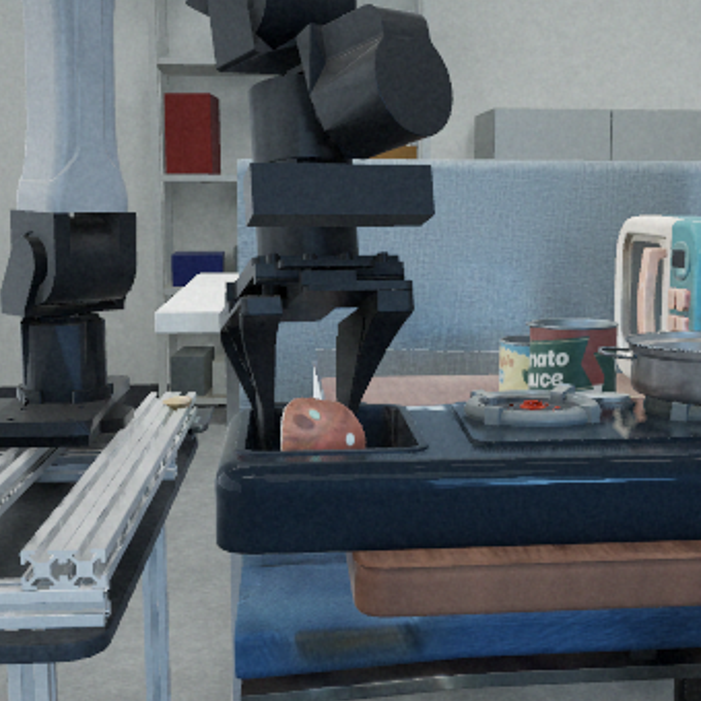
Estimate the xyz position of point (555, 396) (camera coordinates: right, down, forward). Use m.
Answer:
(0.126, 0.028, 0.697)

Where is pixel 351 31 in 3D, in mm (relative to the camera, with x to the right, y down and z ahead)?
(1, -165, 596)

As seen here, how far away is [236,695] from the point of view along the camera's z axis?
190.8cm

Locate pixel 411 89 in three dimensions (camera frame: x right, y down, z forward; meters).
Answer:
(0.031, -0.133, 0.588)

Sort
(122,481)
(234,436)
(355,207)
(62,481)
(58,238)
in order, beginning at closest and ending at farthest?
(355,207) → (234,436) → (122,481) → (58,238) → (62,481)

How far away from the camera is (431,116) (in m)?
0.596

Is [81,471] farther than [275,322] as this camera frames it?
Yes

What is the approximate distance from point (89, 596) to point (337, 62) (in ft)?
0.980

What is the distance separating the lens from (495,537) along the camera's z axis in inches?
22.50

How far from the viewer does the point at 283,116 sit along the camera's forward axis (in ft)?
2.071

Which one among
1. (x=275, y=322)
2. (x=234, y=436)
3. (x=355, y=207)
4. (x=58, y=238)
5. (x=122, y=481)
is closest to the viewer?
(x=355, y=207)

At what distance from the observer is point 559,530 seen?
1.880 ft

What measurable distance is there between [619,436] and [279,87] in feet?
0.871

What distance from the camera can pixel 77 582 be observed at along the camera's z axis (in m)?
0.573

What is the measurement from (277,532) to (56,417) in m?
0.288

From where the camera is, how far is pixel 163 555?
102.1 cm

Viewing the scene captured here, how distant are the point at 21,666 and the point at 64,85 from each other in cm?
40.8

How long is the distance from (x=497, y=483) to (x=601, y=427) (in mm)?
97

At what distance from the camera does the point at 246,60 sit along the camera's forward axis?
0.633m

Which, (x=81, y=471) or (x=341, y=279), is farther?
(x=81, y=471)

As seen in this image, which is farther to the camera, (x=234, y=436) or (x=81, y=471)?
(x=81, y=471)

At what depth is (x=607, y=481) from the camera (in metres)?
0.571

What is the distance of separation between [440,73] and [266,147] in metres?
0.104
